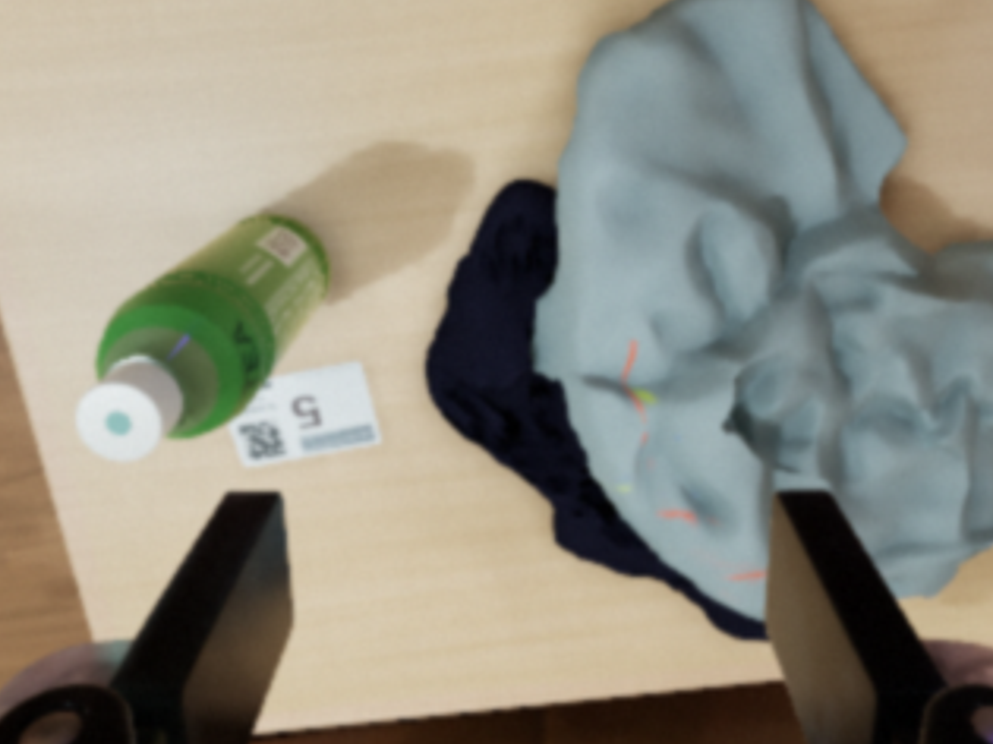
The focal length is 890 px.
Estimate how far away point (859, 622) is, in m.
0.09
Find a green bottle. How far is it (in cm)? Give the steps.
Position in the image: (209, 326)
Opposite edges: (170, 271), (270, 371)
Apparent size = √((270 - 170)² + (371 - 271)²) = 141 px
Actual size ≈ 5.9 cm
Depth = focal length × actual size / apparent size = 890 × 5.9 / 141 = 37.2 cm
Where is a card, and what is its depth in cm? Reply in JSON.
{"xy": [288, 411], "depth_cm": 53.0}
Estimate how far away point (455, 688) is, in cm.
58.4
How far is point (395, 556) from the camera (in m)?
0.56
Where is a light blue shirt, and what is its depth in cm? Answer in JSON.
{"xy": [732, 244], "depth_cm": 43.5}
